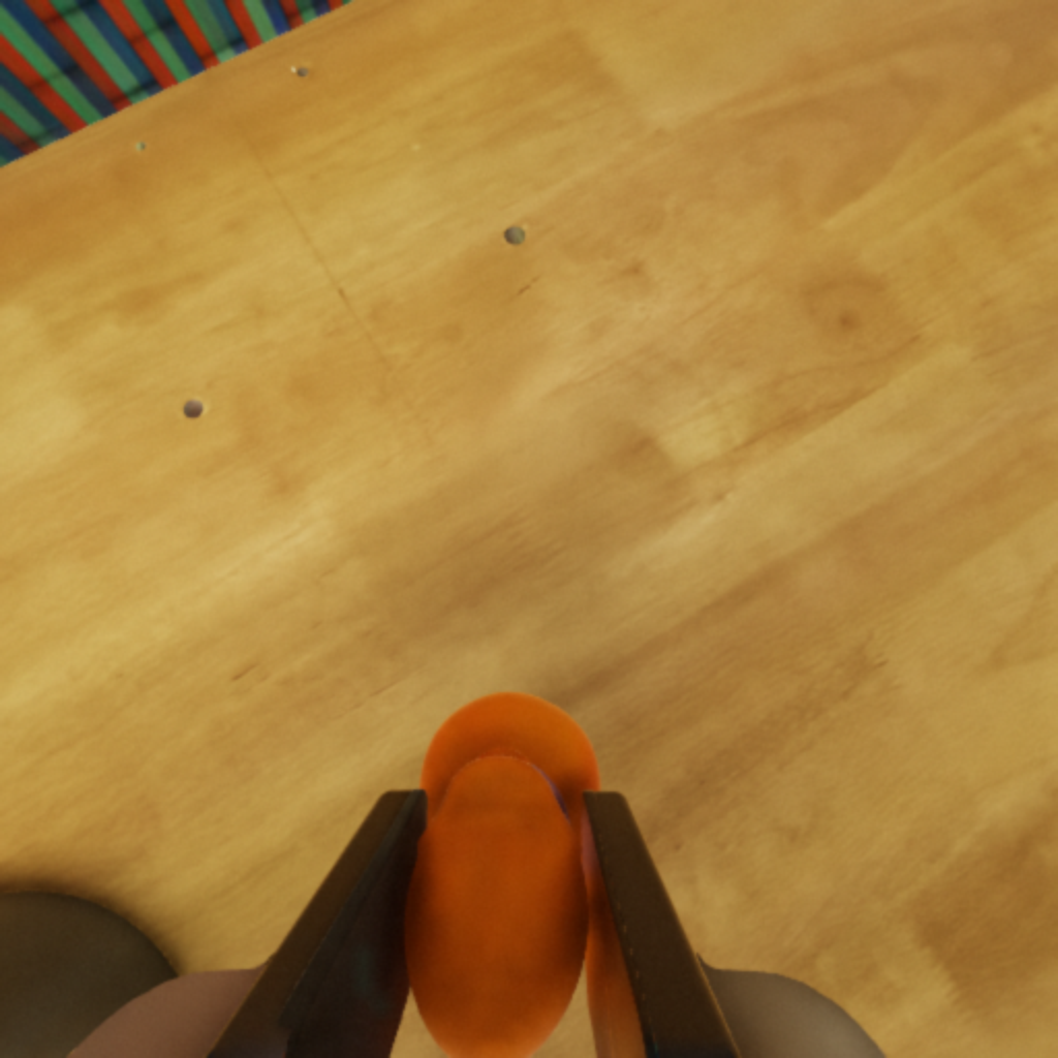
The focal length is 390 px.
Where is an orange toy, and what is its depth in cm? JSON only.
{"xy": [513, 784], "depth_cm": 4.9}
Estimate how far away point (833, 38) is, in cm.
19.1
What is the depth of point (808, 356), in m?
0.17
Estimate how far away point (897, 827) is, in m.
0.14
